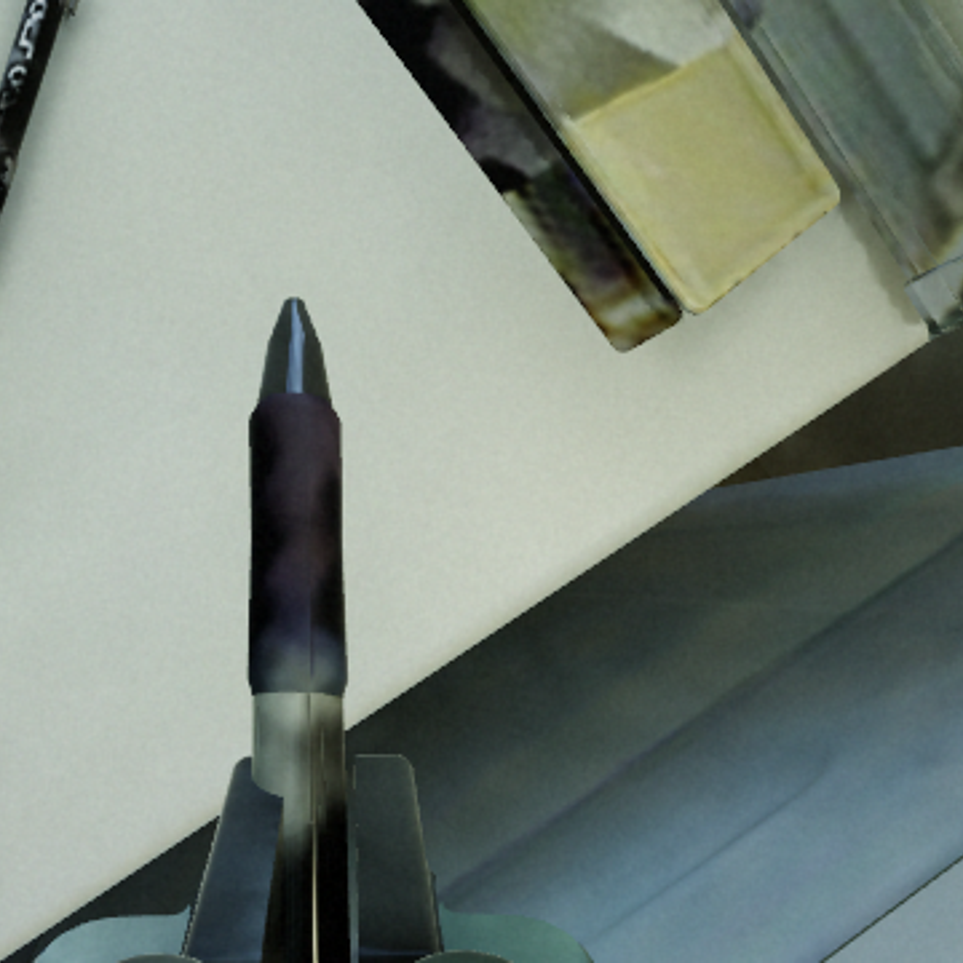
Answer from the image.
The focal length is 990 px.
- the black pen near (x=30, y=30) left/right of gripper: left
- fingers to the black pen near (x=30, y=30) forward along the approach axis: 184 millimetres
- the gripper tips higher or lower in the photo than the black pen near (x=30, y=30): lower
